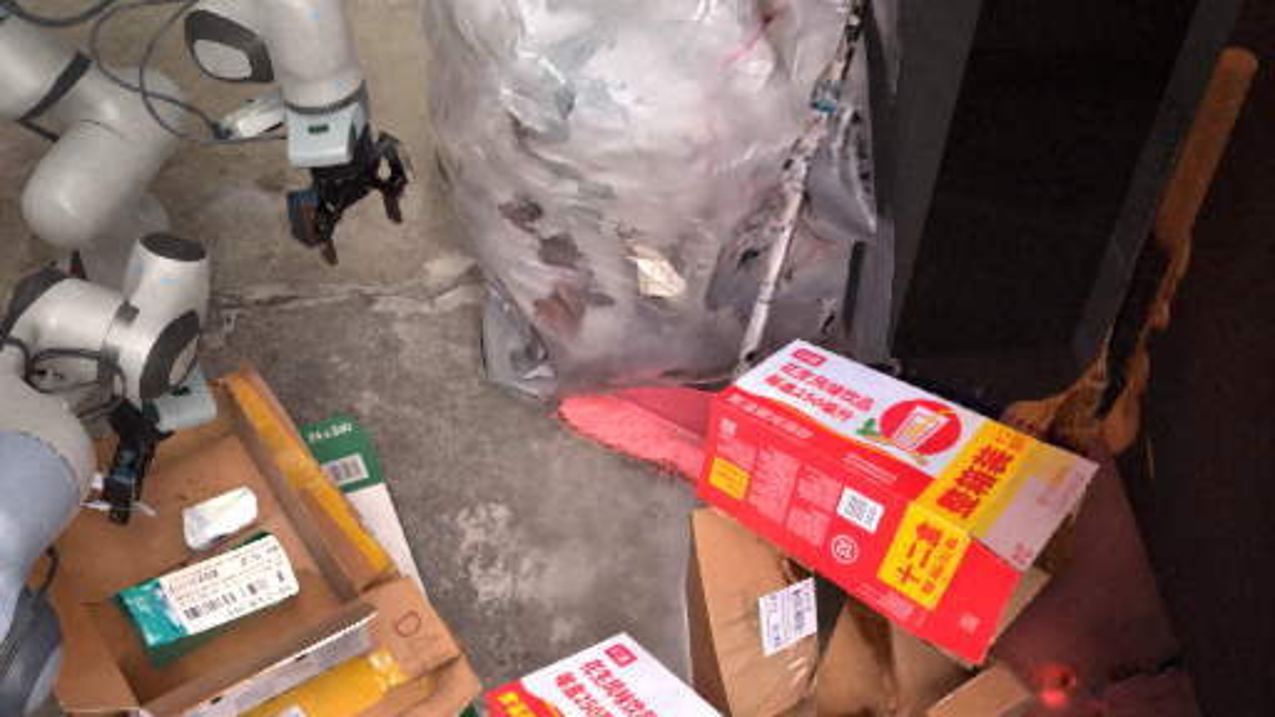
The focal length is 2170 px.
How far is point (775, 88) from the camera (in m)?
2.473
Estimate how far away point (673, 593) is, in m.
2.613
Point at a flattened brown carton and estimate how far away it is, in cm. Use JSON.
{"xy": [392, 698], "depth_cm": 238.6}
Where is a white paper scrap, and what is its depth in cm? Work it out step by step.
Location: (230, 511)
Edge pixels: (184, 536), (255, 495)
Span in the image = √((255 − 184)² + (536 − 495)²) = 82 px
Physical span ≈ 9.3 cm
Depth = focal length × physical span ÷ span in the image = 2170 × 9.3 ÷ 82 = 246.1 cm
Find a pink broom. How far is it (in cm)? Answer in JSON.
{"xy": [646, 414], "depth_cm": 273.5}
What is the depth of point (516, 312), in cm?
279.8
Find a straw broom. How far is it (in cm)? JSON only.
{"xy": [1154, 270], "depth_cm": 223.7}
